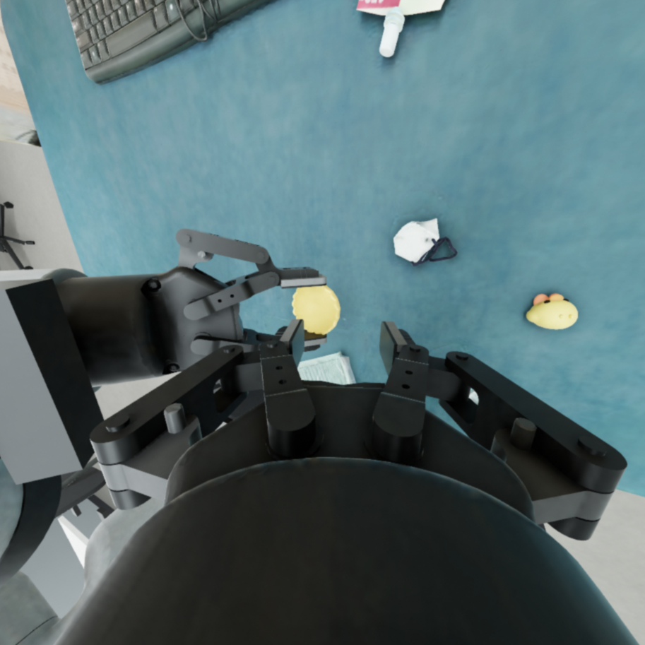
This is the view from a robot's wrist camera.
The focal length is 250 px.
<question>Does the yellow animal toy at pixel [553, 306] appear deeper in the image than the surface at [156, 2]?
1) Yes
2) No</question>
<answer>2</answer>
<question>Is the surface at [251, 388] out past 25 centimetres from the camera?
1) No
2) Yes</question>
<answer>1</answer>
